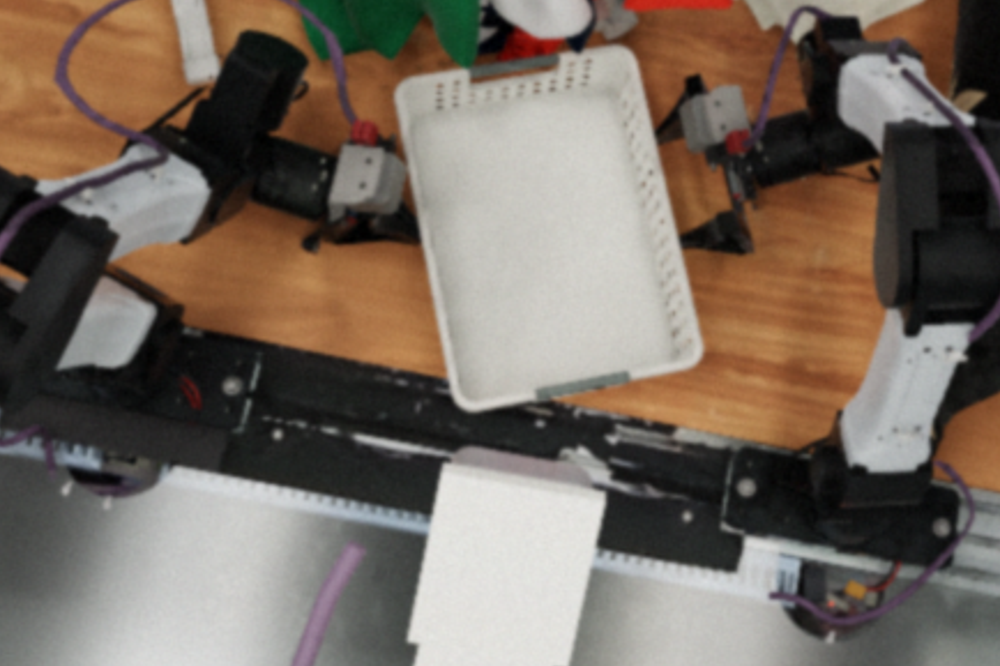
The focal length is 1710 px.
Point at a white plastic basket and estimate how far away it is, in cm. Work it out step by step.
Position in the image: (570, 305)
Edges: (517, 60), (581, 391)
Apparent size = √((581 − 517)² + (391 − 60)²) = 337 px
Physical size ≈ 29.4 cm
Distance from the camera = focal length × physical size / apparent size = 1710 × 29.4 / 337 = 149.2 cm
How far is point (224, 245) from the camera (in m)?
1.48
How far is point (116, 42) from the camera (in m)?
1.51
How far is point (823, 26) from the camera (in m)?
1.45
